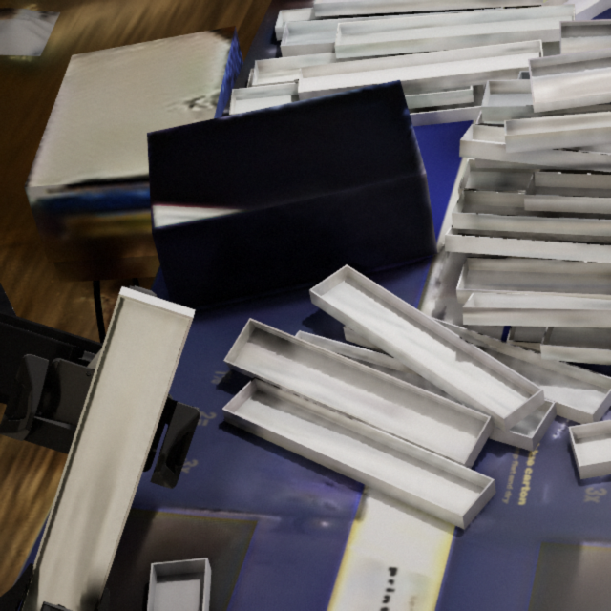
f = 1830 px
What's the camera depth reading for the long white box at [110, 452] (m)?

Around 1.33 m

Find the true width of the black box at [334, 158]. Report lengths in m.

Around 0.30 m

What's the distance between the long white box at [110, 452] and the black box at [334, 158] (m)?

Around 0.76 m

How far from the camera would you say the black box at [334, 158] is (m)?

Around 2.02 m

